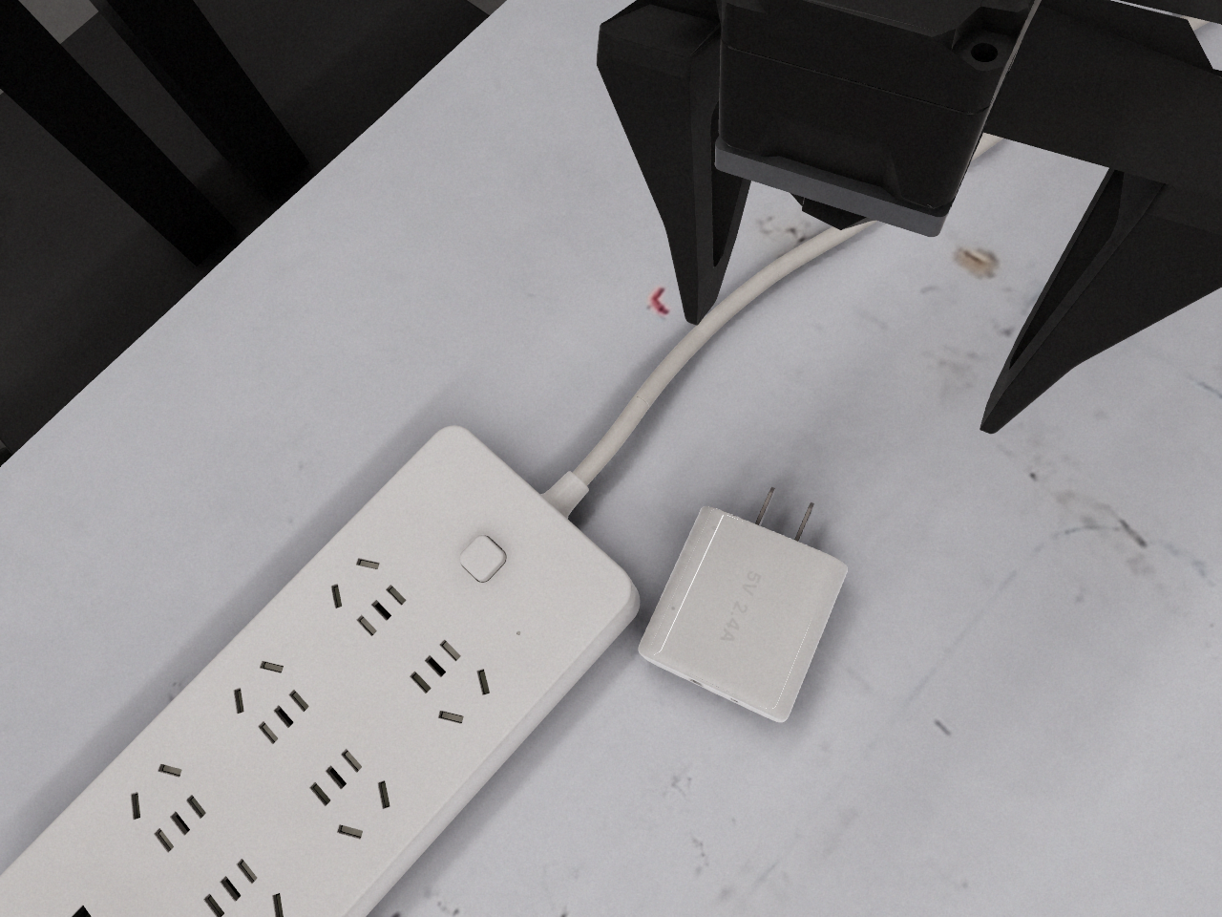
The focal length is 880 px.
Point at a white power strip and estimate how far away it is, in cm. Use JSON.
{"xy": [378, 684], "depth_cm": 26.7}
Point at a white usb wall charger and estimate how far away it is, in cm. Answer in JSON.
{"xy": [745, 584], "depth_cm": 25.9}
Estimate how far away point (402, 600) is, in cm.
27.6
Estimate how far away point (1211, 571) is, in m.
0.271
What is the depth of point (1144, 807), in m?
0.253
